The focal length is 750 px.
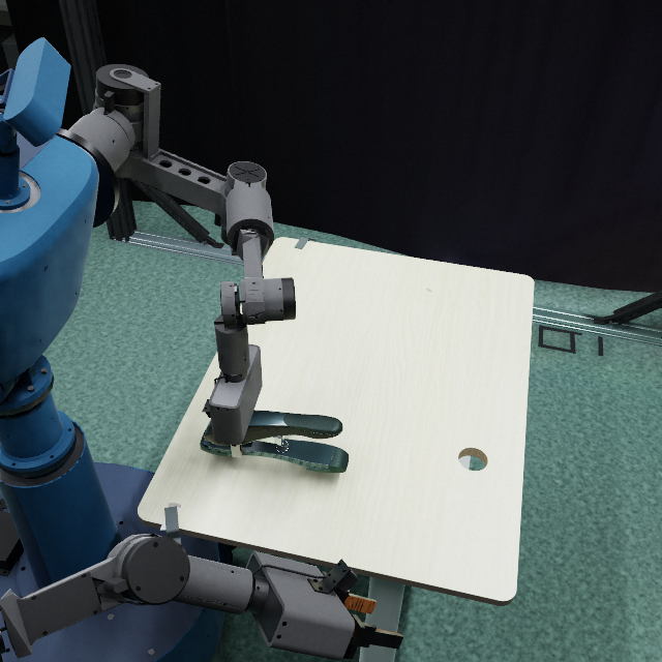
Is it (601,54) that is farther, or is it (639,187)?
(639,187)

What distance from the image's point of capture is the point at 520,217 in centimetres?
257.5

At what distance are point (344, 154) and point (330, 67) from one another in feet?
1.05

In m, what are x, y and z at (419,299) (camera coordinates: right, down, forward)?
(0.189, -0.067, 1.600)

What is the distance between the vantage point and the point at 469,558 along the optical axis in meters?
1.14

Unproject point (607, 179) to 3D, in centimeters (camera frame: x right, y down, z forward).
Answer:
(89.9, -49.2, 242.9)

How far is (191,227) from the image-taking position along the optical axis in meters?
2.77

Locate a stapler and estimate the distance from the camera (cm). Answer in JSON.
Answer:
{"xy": [267, 425], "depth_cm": 117.5}

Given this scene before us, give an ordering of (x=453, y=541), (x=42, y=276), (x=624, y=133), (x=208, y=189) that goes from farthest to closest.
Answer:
(x=624, y=133), (x=208, y=189), (x=453, y=541), (x=42, y=276)

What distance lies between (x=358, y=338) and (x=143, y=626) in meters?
0.70

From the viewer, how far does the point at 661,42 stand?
2.12 metres

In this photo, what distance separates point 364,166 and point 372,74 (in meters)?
0.34

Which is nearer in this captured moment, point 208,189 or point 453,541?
point 453,541

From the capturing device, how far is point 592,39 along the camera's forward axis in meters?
2.13

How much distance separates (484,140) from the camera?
2.45 m

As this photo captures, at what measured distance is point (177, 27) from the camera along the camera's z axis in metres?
2.55

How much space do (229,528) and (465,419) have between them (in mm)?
466

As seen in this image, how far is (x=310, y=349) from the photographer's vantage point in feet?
4.85
